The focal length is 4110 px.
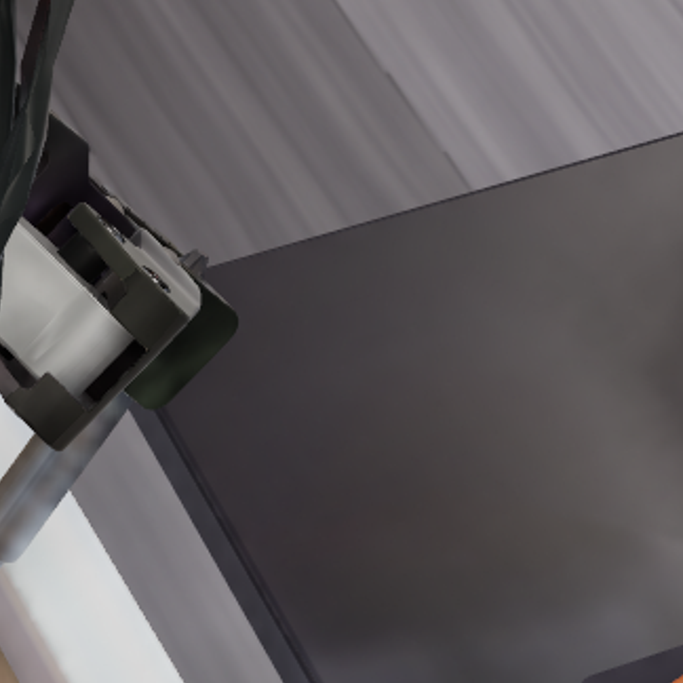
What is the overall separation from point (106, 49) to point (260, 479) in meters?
1.158

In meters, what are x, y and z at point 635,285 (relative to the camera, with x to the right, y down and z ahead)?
(0.063, -0.012, 0.880)

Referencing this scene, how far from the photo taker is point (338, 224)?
1904 mm

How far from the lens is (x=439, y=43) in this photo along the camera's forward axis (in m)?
1.992

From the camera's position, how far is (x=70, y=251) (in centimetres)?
55.9

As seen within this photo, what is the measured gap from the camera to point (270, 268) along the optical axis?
87.6cm

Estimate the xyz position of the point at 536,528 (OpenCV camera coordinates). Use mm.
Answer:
(39, 38, 831)

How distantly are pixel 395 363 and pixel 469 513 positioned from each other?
4.3 centimetres

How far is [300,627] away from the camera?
2.655 ft

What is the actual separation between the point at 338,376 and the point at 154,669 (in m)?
0.170

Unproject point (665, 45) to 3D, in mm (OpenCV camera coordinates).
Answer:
(158, -144, 1999)

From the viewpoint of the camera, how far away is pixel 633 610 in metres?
0.817

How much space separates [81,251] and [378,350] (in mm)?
307

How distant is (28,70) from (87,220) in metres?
0.078

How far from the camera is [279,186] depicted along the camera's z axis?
191.9 cm

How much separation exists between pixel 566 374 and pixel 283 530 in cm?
7.5

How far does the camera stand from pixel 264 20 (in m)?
1.997

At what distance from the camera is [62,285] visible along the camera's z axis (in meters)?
0.553
